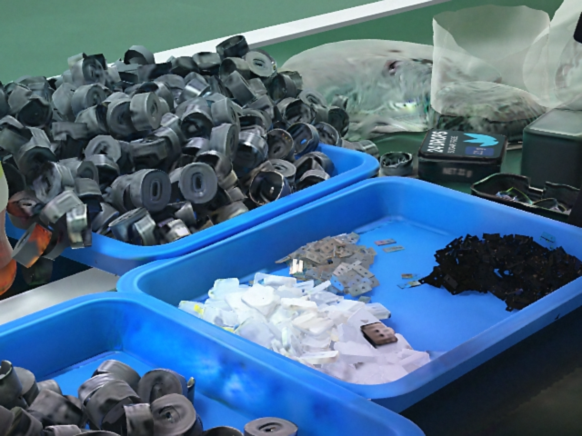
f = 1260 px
Q1. Work out whether the dark grey cylinder seen at (x=145, y=192) or the spot at pixel (x=184, y=349) is the more distant one.
A1. The dark grey cylinder seen at (x=145, y=192), by depth.

Q2. Which sits closer to the camera, the spot at pixel (x=38, y=151) or the spot at pixel (x=55, y=399), in this frame?
A2. Should be the spot at pixel (x=55, y=399).

Q3. Camera distance of the black mint tin seen at (x=460, y=170)? Measure in cm. Roughly is fine.
A3. It's roughly 102 centimetres from the lens.

